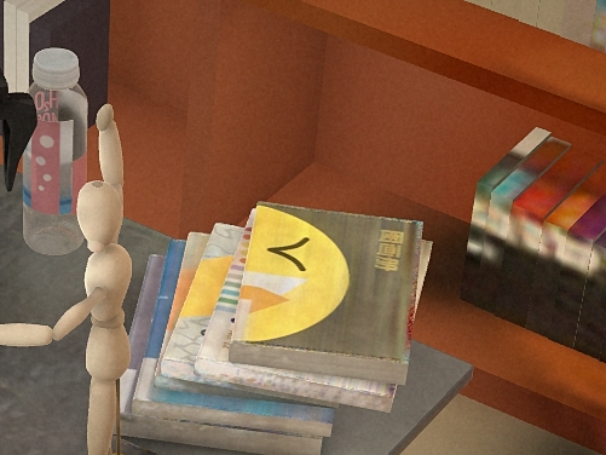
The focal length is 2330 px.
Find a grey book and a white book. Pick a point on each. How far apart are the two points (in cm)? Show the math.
Grey book: at (299, 309), depth ≈ 193.1 cm
White book: at (254, 376), depth ≈ 190.0 cm
Difference in the image plane ≈ 6.6 cm
Depth difference = 193.1 - 190.0 = 3.1 cm
Distance = √(difference in the image plane² + depth difference²) = √(6.6² + 3.1²) = 7.3 cm
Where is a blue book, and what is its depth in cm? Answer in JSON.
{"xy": [161, 399], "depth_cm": 193.1}
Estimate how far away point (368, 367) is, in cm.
189.3
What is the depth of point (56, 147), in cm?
206.3
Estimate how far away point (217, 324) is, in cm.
193.7
